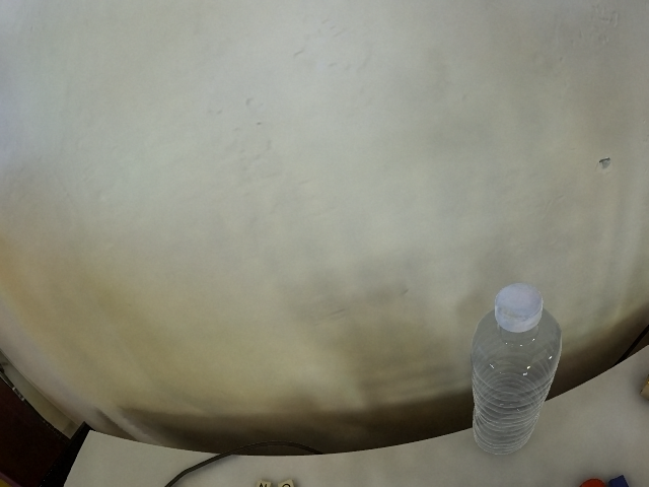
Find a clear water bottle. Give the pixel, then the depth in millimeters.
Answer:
(531, 353), 132 millimeters

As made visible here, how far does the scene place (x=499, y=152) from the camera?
165mm

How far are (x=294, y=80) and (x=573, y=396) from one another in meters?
0.383

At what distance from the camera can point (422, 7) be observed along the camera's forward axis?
0.126 metres

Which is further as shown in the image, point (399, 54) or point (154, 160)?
point (154, 160)

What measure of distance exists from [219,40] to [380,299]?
0.732 ft

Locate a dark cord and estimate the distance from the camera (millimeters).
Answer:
(211, 460), 303 millimeters

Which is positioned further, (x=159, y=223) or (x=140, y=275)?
(x=140, y=275)

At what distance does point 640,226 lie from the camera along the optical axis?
0.168 metres

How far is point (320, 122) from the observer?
6.70 inches

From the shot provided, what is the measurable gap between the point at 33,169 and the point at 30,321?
1.389ft

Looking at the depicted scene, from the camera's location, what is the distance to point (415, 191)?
0.186 metres

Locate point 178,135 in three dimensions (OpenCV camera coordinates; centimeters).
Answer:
(-10.1, -7.5, 18.1)

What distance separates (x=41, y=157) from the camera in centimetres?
19.7

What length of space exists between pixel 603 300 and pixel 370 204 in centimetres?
28.3

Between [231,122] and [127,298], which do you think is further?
[127,298]

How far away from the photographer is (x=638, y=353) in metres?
0.186

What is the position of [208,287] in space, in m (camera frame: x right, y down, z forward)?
(-0.104, 0.040, 0.252)

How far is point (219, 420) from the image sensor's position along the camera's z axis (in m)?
0.417
